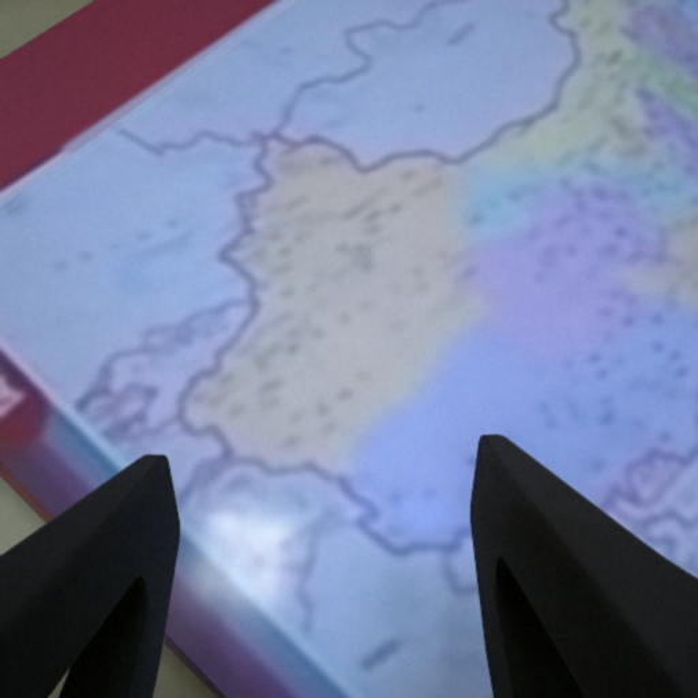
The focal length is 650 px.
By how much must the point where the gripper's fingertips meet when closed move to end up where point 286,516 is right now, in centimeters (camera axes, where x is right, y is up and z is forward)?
(-0.9, -1.7, 4.7)

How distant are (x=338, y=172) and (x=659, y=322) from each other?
3.41 inches

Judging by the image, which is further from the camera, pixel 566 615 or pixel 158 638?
pixel 158 638

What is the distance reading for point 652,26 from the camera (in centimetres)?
19.4

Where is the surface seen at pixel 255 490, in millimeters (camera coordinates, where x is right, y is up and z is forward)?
(-19, -29, 135)

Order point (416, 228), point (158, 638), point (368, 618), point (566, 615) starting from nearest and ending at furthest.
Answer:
point (566, 615) < point (158, 638) < point (368, 618) < point (416, 228)

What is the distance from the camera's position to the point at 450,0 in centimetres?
19.2

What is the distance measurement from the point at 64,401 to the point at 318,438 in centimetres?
5.4

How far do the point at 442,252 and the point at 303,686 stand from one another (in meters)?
0.099

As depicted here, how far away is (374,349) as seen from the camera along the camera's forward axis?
149 millimetres

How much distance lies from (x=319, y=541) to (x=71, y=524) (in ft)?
0.251

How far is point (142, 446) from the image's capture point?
137 millimetres

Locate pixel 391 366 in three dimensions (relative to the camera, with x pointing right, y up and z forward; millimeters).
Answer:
(10, -4, 148)

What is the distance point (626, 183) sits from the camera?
0.564ft

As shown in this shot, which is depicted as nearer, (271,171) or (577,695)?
(577,695)

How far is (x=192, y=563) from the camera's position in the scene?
0.423 feet

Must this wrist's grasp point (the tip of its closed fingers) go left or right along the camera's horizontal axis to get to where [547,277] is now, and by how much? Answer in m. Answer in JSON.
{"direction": "right", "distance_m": 0.052}

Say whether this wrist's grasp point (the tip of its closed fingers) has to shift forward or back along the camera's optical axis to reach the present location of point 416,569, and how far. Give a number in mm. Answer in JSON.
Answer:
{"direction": "forward", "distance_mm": 46}

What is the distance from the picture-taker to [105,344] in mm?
144

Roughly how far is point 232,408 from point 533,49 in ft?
0.438

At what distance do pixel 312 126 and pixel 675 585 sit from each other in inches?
5.87

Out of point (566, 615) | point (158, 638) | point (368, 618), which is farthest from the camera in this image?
point (368, 618)

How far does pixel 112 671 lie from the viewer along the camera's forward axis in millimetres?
70

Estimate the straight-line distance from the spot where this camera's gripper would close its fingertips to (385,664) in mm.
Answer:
59

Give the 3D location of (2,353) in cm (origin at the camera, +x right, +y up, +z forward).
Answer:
(-7.5, -0.1, 14.2)

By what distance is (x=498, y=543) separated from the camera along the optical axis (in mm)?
71

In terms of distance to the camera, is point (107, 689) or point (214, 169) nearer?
point (107, 689)
